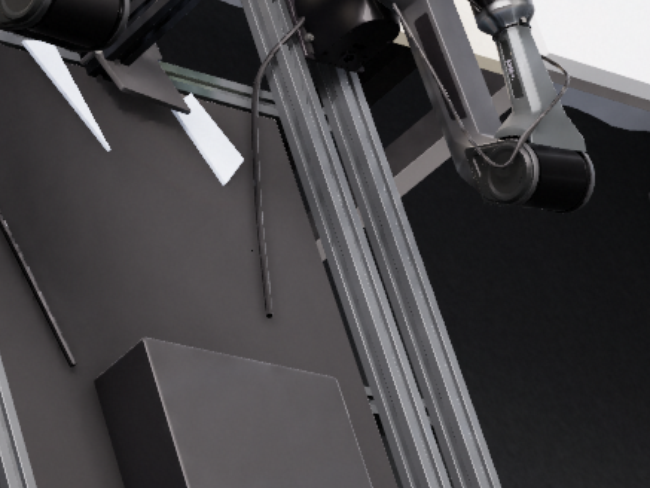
- Please tell me the depth of the thin dark rods @ [269, 313] as seen from the camera.
A) 6.55 m B) 1.66 m C) 3.30 m
- C)
- Distance of pixel [223, 271] from the lens?
A) 2.11 m B) 1.35 m C) 0.86 m D) 3.30 m
- D)
- Tell me how far into the scene the dark box @ [220, 473] sits, measured from the camera.
A) 4.38 m B) 3.00 m
- B)
